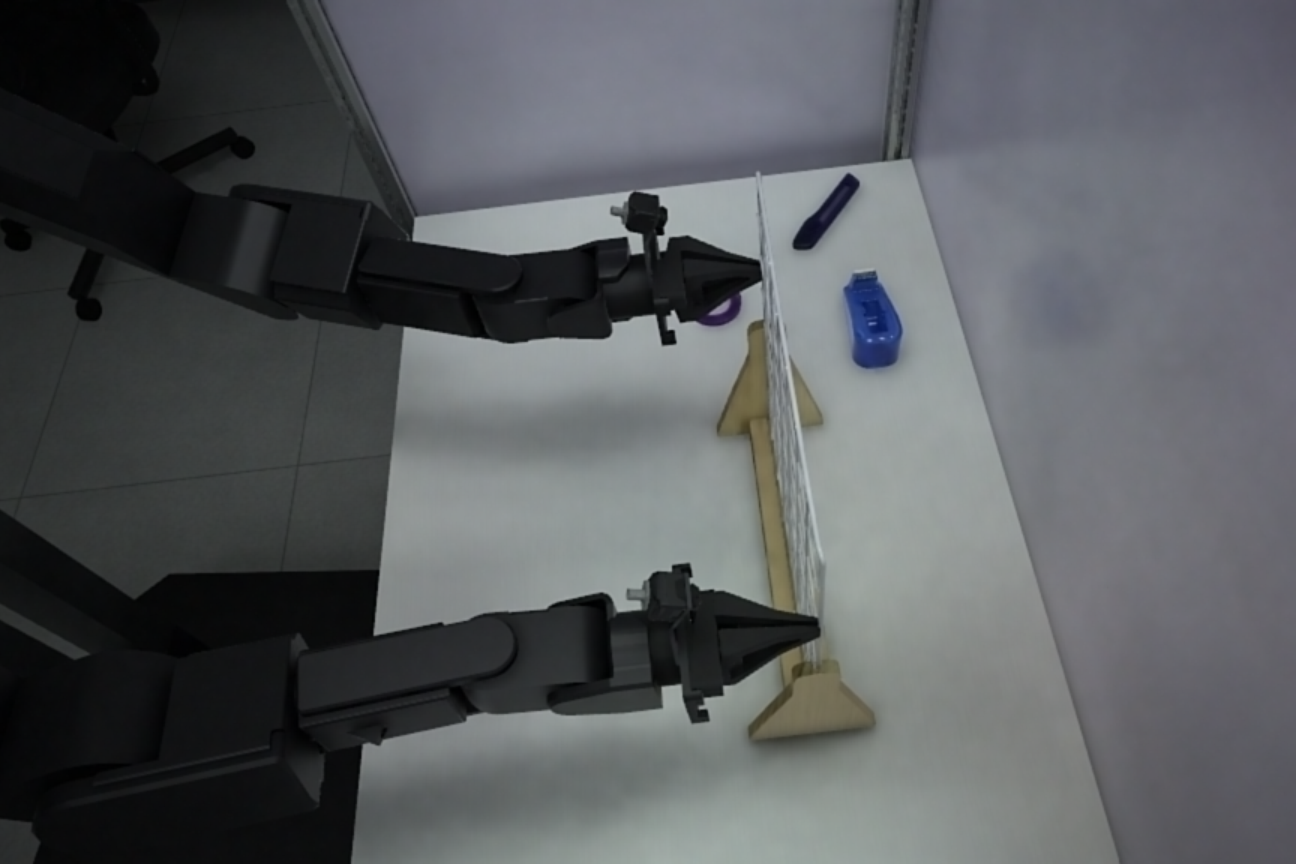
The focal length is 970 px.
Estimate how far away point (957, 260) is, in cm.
117.3
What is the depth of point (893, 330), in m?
1.129
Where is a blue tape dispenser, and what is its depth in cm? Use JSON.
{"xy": [876, 317], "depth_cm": 118.9}
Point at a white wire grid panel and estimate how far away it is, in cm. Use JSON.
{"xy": [807, 543], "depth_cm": 69.3}
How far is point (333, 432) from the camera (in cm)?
210.3
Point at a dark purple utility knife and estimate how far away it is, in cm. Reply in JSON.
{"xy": [803, 242], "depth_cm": 126.7}
